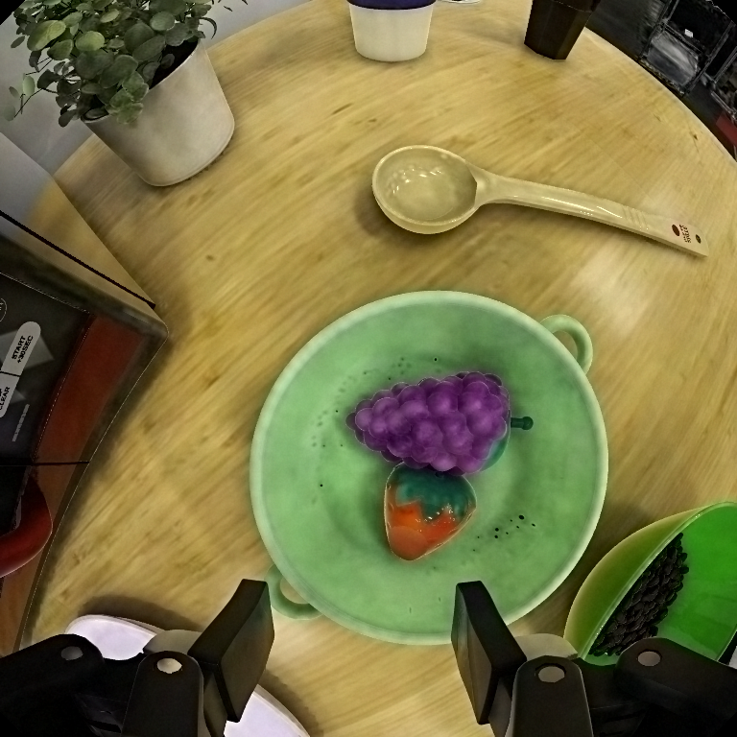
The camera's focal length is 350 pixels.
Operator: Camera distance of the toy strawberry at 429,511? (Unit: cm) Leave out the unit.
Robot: 13.5
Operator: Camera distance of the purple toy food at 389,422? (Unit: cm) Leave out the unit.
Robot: 14.9
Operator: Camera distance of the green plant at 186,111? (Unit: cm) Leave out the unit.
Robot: 16.3
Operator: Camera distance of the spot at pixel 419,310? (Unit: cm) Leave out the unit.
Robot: 14.9
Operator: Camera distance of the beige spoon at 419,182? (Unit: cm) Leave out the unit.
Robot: 20.1
